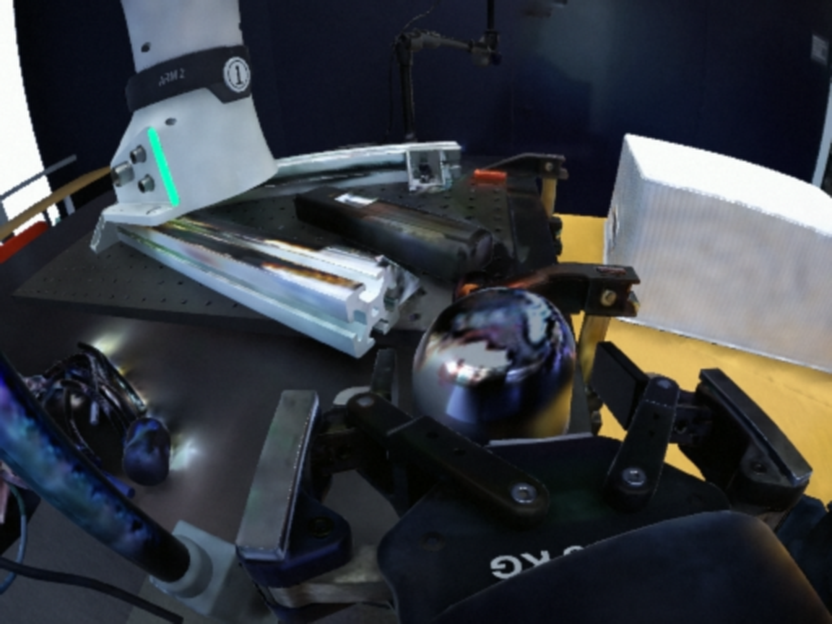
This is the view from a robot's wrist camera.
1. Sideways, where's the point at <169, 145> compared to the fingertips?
247 mm left
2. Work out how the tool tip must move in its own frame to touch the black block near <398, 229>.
48 mm left, 41 mm up, 112 mm forward
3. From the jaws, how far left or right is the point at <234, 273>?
153 mm left
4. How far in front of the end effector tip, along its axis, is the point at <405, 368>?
35 mm
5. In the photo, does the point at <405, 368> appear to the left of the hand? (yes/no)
yes
